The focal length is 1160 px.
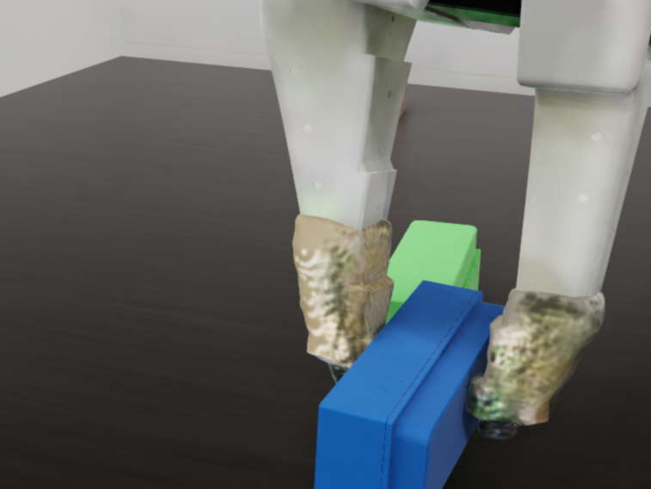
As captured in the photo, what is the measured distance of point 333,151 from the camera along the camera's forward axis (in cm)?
19.9

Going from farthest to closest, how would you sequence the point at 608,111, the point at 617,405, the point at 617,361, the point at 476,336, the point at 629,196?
the point at 629,196 > the point at 617,361 > the point at 617,405 > the point at 476,336 > the point at 608,111

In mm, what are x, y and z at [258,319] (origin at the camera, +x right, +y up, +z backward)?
(-17, -19, -289)

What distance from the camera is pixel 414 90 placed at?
0.537m

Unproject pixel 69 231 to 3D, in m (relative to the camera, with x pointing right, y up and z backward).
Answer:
(-0.077, 0.004, -0.347)

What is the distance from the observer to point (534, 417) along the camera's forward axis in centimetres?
19.3

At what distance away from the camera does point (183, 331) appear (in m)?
0.281

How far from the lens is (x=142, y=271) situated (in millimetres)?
317

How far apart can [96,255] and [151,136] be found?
0.131 m

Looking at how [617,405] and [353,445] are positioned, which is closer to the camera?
[353,445]

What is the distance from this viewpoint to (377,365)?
0.195 meters

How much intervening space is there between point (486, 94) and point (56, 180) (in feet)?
0.725

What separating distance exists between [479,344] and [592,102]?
4.9 centimetres

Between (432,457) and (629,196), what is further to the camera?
(629,196)

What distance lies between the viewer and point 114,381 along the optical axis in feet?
0.838

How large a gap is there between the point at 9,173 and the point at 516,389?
25.6 centimetres

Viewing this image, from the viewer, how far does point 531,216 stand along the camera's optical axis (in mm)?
189

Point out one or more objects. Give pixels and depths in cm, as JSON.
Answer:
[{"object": "blue toy brick", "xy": [376, 448], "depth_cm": 18.0}]
